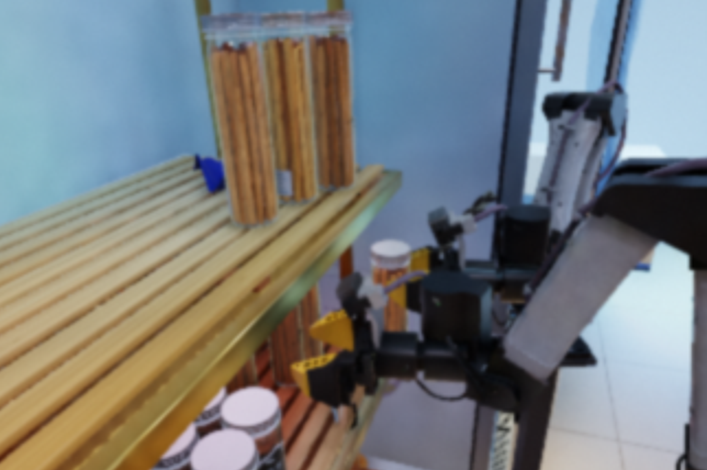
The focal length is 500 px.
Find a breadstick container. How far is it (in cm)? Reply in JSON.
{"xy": [229, 53], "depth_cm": 45.7}
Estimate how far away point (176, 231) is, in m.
0.556
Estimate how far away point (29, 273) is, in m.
0.461
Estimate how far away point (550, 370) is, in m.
0.492
